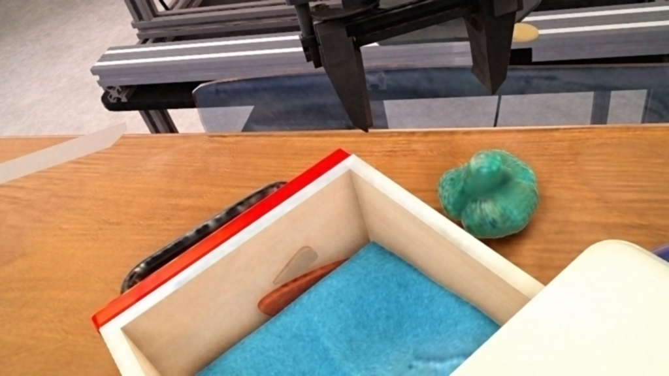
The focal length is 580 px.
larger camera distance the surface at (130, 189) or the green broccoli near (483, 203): The surface at (130, 189)
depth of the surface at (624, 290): 0.15 m
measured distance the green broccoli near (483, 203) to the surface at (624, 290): 0.14 m
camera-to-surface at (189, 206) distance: 0.37 m
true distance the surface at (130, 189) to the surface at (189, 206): 0.05 m
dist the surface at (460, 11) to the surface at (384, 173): 0.12 m
